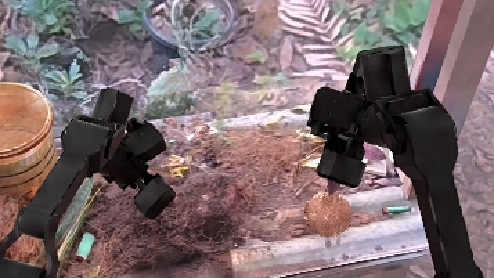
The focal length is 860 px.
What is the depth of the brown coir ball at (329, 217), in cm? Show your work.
Actual size ≈ 8.2 cm
Endpoints: (318, 193), (337, 234)
Size in pixels = √((337 - 318)² + (234 - 193)²) = 45 px
Distance = focal length × actual size / size in pixels = 860 × 8.2 / 45 = 156.7 cm
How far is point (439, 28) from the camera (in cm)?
142.9
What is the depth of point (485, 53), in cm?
139.1
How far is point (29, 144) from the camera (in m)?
1.458
